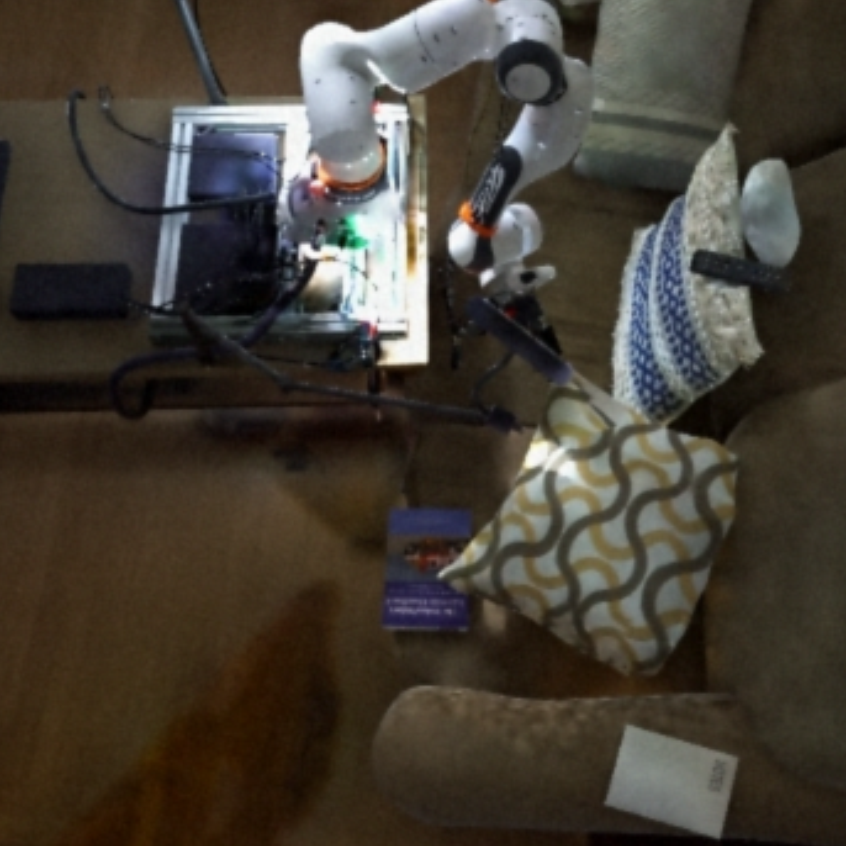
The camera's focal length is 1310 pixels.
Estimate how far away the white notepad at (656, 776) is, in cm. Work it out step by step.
Physical span ~ 18.5 cm
Edge pixels: (617, 764), (729, 798)
Span in the image = sqrt((729 - 617)**2 + (798 - 764)**2) = 117 px
Depth = focal length * physical span / span in the image = 1310 * 18.5 / 117 = 207.1 cm
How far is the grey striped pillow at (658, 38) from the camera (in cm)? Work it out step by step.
Physical span ~ 30.9 cm
Edge pixels: (597, 28), (739, 52)
Span in the image = sqrt((739 - 597)**2 + (52 - 28)**2) = 144 px
Depth = focal length * physical span / span in the image = 1310 * 30.9 / 144 = 281.1 cm
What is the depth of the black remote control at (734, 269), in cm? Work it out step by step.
Physical span ~ 17.9 cm
Edge pixels: (691, 259), (789, 282)
Span in the image = sqrt((789 - 691)**2 + (282 - 259)**2) = 101 px
Depth = focal length * physical span / span in the image = 1310 * 17.9 / 101 = 232.2 cm
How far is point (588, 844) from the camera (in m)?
2.732
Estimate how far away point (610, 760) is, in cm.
209.4
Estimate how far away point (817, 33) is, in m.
2.630
